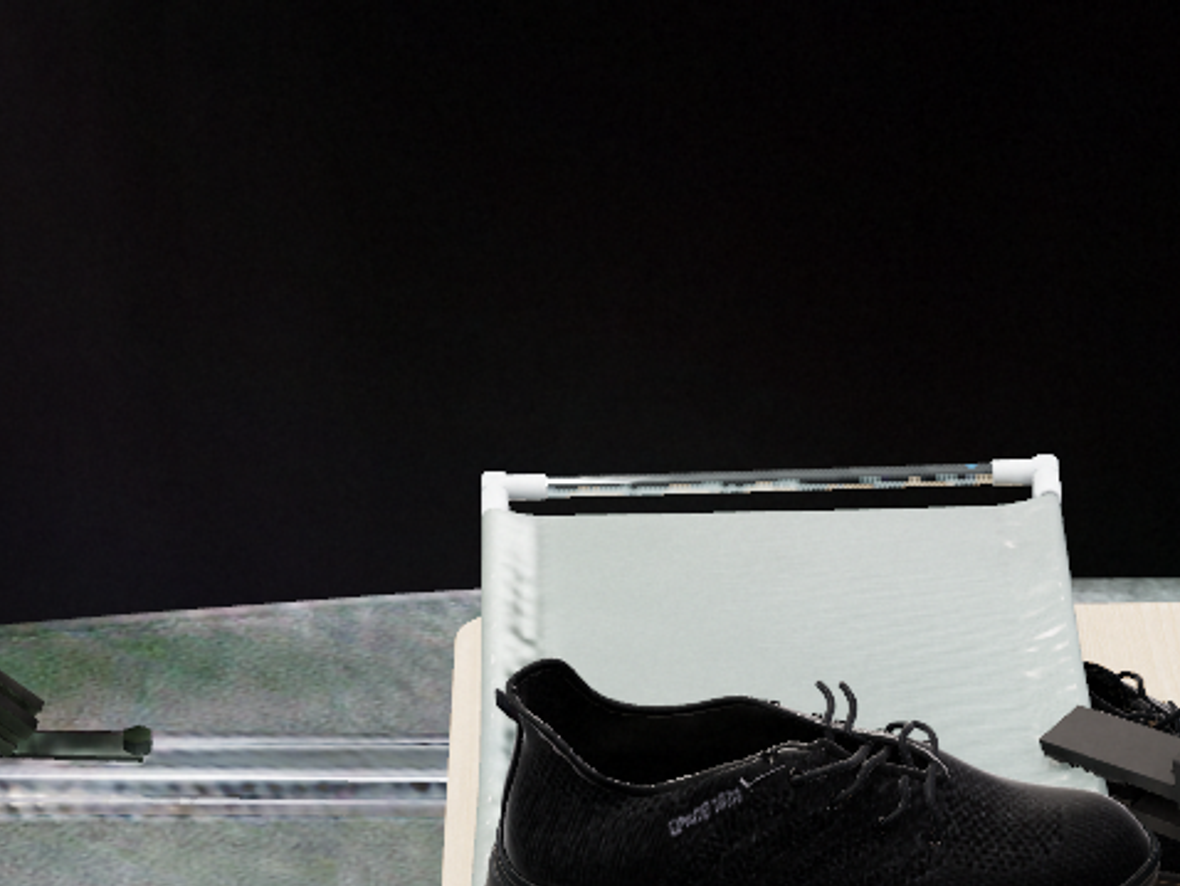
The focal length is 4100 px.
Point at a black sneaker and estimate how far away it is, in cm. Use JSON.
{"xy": [702, 788], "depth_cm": 163.3}
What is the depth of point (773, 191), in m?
3.093
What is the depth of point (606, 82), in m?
3.064
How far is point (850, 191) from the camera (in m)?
3.077
